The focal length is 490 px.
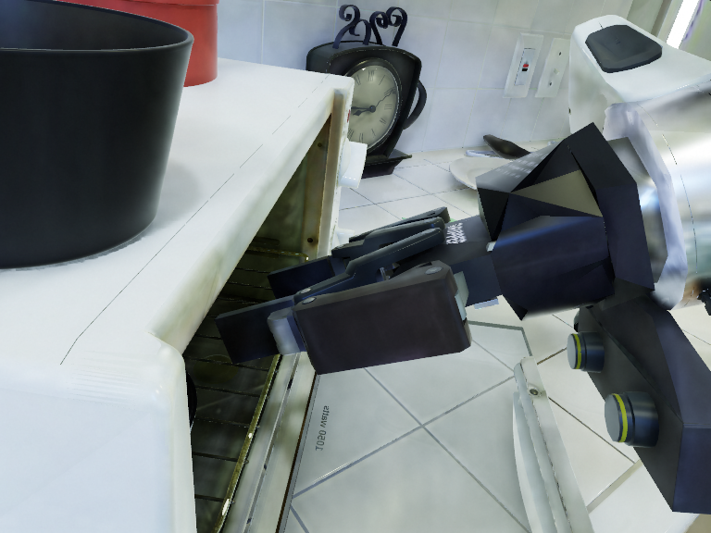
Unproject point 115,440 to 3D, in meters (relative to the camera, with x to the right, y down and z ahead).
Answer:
(-0.043, 0.031, 0.088)

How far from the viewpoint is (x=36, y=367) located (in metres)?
0.085

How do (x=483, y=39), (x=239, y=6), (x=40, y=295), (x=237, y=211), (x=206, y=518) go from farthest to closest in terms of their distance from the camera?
1. (x=483, y=39)
2. (x=239, y=6)
3. (x=206, y=518)
4. (x=237, y=211)
5. (x=40, y=295)

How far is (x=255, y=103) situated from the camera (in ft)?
0.884

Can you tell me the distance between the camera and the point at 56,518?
3.82 inches

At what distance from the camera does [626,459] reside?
35.2cm

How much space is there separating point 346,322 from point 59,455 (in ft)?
0.314

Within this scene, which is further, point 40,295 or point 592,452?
point 592,452

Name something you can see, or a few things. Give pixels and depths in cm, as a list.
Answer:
- black serving spoon [498, 145]: 100.3 cm
- oven rack [224, 513]: 20.0 cm
- black clock [391, 83]: 71.6 cm

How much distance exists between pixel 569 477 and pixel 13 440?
28.2 centimetres

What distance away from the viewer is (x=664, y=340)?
19.3 cm

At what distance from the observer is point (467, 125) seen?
37.91 inches

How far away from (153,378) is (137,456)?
0.048ft

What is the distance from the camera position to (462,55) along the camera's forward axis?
867 mm

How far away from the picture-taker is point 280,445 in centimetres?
28.4

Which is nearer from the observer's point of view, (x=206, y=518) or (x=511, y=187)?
(x=511, y=187)

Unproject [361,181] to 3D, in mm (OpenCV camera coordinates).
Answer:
(9, -132, 769)

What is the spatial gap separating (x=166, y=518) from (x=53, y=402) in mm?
30
